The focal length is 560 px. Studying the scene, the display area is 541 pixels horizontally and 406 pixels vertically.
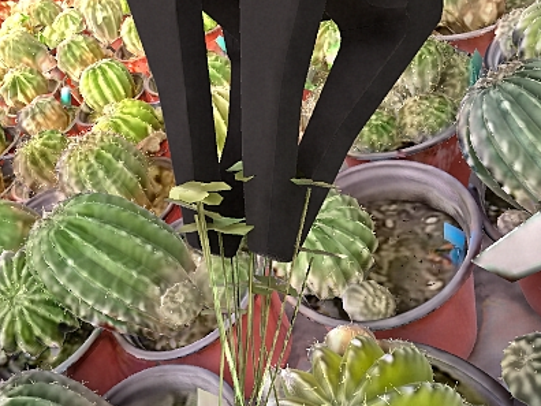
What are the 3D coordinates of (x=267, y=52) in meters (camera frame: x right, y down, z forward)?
(-0.001, -0.027, 0.100)

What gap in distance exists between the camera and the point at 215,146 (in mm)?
119

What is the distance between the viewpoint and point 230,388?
294 millimetres

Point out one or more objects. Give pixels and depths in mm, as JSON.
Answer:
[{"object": "clover weed", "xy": [227, 226], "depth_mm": 109}]

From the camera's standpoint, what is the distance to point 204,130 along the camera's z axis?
115mm

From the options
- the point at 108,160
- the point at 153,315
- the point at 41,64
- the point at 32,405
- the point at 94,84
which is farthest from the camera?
the point at 41,64

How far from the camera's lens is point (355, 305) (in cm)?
29.4

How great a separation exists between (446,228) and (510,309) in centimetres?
10.1

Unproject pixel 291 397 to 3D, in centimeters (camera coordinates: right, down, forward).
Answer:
(0.7, 7.2, 21.8)

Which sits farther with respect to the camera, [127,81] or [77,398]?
[127,81]

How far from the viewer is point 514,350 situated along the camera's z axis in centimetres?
23.5

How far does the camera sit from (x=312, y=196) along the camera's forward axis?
0.118 m

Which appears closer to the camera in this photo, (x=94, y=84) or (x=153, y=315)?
(x=153, y=315)

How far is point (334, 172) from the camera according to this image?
0.124m

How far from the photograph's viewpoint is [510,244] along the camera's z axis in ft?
0.861

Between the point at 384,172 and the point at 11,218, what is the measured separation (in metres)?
0.301

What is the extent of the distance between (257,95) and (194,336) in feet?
0.904

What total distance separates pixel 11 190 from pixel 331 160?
1.710 ft
